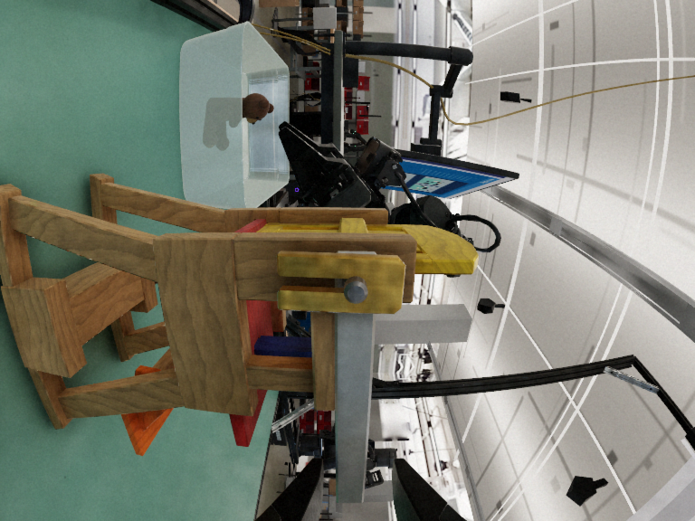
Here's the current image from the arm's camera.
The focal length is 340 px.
depth reading for the tray at column 351, row 414 - 10.8 centimetres
dist the teddy at column 253, row 105 to the spot at pixel column 153, row 110 - 12.3 centimetres
depth to the teddy at column 253, row 105 - 32.9 centimetres
range to the spot at pixel column 391, row 226 - 16.6 centimetres
additional distance the spot at pixel column 434, row 207 beyond the spot at pixel column 153, row 110 - 14.0 centimetres
point-to-point distance the tray at column 351, row 414–the spot at pixel column 122, row 430 - 19.5 centimetres
measured depth of the spot at pixel column 206, row 464 - 32.6 centimetres
lens-to-spot at pixel column 52, row 258 distance - 13.7 centimetres
